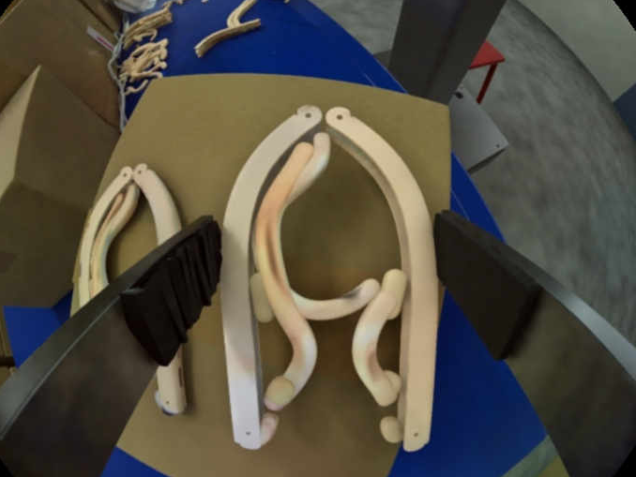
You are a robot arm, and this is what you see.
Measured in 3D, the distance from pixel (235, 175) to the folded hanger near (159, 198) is 4.0 centimetres.
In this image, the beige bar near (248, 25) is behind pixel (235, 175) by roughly 23.5 centimetres.
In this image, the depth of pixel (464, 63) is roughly 44.9 centimetres.
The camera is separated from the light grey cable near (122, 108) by 32.1 centimetres.
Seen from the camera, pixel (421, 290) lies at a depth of 7.8 centimetres.
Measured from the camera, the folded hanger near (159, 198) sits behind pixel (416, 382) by 4.0 centimetres.
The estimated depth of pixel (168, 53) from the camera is 36.8 centimetres.
